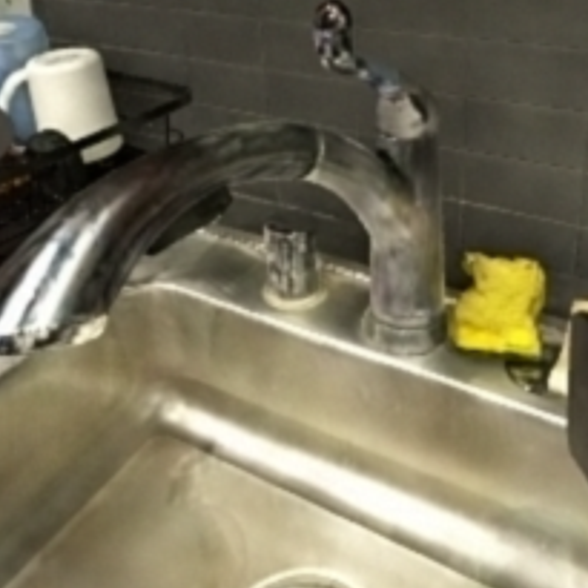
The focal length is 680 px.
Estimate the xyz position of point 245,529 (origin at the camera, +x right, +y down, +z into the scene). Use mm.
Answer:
(-32, 163, 562)

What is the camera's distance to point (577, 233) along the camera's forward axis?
0.534 metres

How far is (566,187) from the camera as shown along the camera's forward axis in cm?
51.7

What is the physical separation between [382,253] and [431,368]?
8.5cm

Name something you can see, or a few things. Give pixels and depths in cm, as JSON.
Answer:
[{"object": "tap spout", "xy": [388, 193], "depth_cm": 41.7}]

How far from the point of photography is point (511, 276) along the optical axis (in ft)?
1.713

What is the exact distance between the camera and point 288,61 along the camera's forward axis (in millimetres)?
588

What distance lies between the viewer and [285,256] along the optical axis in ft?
1.721

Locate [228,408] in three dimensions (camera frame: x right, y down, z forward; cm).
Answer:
(-5.2, 8.9, 62.3)

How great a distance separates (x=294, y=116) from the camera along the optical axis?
2.030 ft

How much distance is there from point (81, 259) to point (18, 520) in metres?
0.359

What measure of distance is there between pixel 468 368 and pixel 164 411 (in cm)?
28.7

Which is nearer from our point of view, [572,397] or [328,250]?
[572,397]

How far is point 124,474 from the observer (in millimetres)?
604

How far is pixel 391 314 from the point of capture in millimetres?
486

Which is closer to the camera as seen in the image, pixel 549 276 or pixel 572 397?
pixel 572 397

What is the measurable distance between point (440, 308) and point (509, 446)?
0.096 m
